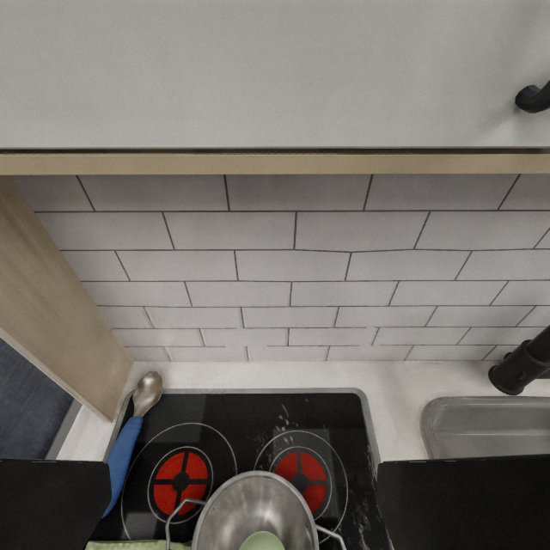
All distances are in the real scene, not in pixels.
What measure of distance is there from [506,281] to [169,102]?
0.31 meters

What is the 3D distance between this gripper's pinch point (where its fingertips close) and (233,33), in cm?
13.7

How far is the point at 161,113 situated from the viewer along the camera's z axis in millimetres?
114

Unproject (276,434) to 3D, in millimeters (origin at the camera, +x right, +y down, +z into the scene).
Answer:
(1, 169, 314)

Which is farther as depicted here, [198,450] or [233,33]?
[198,450]

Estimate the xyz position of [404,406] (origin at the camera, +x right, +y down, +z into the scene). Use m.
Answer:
(0.147, 0.150, 0.337)

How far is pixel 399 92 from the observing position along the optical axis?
0.11 meters

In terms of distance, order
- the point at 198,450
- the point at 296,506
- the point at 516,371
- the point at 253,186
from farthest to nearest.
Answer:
1. the point at 516,371
2. the point at 198,450
3. the point at 296,506
4. the point at 253,186

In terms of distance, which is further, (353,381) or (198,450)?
(353,381)

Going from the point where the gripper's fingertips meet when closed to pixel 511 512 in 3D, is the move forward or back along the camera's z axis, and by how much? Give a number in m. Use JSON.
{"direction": "back", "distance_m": 0.045}

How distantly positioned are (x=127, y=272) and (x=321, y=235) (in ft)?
0.57

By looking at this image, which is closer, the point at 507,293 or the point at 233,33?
the point at 233,33

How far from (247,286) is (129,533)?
23.7 cm

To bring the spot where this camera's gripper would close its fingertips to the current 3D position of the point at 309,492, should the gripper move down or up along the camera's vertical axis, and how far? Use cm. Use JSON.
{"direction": "down", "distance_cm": 14.8}

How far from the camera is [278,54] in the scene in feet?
0.33

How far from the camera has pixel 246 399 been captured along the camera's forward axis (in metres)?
0.34

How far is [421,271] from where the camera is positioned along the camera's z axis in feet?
0.87

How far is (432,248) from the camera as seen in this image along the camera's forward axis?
0.24 m

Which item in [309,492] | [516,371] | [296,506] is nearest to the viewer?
[296,506]

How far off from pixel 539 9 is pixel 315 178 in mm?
122

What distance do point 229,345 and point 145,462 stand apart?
139 mm

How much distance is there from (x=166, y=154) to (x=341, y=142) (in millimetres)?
74

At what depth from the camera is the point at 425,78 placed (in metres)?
0.11

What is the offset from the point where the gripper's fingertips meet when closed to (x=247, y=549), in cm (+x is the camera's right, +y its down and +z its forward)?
(-1.2, 15.0, 14.2)

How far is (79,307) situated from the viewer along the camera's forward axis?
0.890 ft

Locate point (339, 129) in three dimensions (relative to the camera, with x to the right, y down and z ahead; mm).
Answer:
(26, -58, 119)

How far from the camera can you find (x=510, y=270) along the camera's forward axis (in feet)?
0.86
